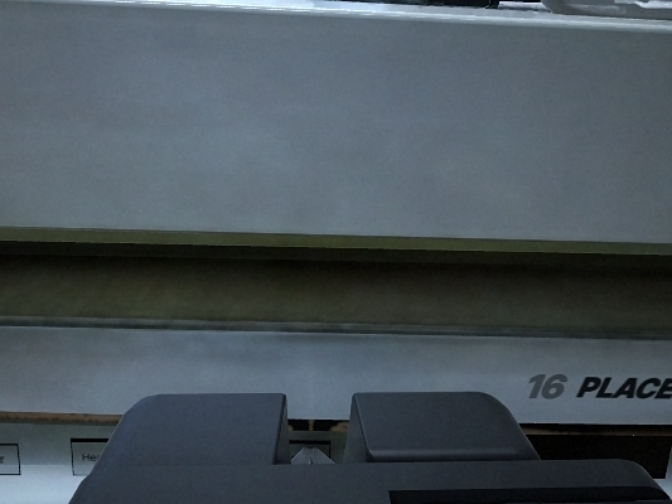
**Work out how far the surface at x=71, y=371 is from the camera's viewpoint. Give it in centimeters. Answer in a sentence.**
Relative to the camera, the surface at x=71, y=371 sits at a depth of 10.2 cm.

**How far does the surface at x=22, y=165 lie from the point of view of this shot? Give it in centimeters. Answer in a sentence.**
The surface at x=22, y=165 is at a depth of 6.1 cm.

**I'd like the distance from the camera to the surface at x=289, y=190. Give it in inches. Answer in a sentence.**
The distance between the lens and the surface at x=289, y=190 is 2.6 in.

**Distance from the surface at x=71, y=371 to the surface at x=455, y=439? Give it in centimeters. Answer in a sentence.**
A straight line from the surface at x=455, y=439 to the surface at x=71, y=371 would be 10.4 cm long.

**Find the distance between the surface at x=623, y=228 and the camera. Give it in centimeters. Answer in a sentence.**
In camera coordinates, the surface at x=623, y=228 has a depth of 7.4 cm.

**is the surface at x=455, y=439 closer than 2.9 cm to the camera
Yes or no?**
no

